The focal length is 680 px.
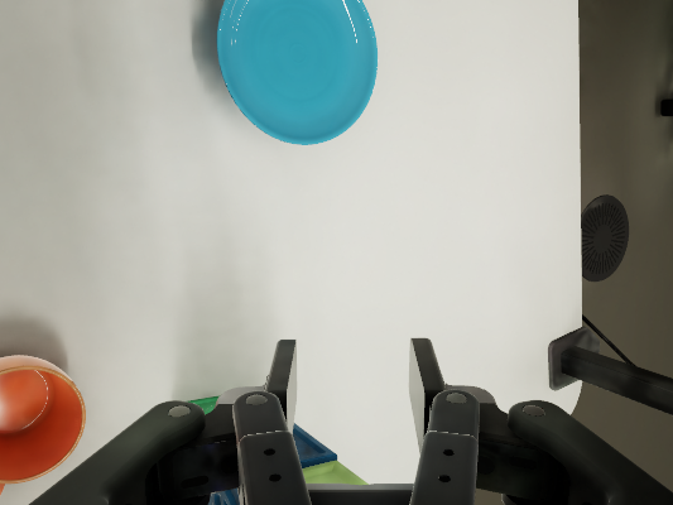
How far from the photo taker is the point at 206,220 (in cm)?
40.1

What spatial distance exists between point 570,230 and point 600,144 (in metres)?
1.13

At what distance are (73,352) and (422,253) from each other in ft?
0.81

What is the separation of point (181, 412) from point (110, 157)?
23.8 cm

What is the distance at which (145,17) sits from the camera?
365 millimetres

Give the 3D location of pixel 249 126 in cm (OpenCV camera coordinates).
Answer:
(-5.2, -7.5, 40.7)

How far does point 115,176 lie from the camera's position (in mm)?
369

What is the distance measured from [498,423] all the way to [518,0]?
16.64 inches

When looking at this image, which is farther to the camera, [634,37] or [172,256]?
[634,37]

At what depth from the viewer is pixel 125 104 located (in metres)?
0.37

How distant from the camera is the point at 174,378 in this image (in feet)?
1.33

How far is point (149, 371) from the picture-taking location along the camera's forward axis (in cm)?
39.7

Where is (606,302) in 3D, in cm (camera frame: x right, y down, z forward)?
(68.8, 12.7, 171.1)

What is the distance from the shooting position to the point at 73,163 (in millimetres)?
357

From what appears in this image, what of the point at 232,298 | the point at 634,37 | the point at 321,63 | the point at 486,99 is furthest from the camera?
the point at 634,37

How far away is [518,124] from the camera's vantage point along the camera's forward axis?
1.731ft

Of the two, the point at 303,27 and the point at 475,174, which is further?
the point at 475,174
